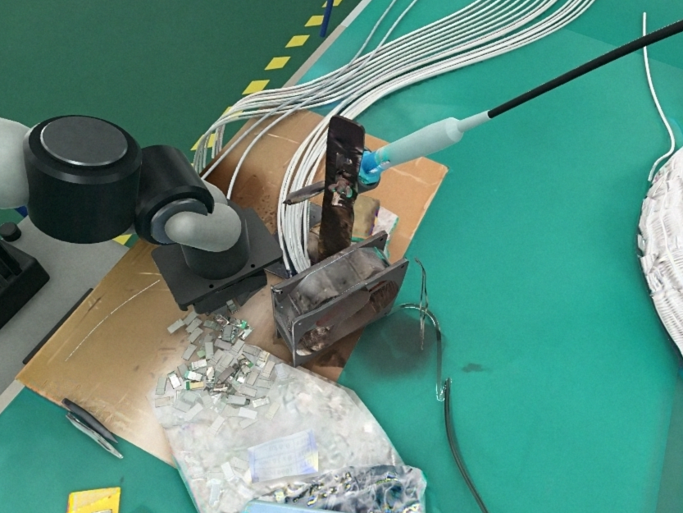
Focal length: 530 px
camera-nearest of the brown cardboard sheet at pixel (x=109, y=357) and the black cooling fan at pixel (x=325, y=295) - The black cooling fan.
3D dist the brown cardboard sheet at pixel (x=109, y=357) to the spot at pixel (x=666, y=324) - 59.1 centimeters.
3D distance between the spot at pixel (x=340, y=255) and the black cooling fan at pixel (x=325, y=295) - 4.1 centimeters.
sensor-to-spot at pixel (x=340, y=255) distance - 46.6 centimeters.
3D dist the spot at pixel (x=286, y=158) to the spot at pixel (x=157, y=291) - 23.6 centimeters.
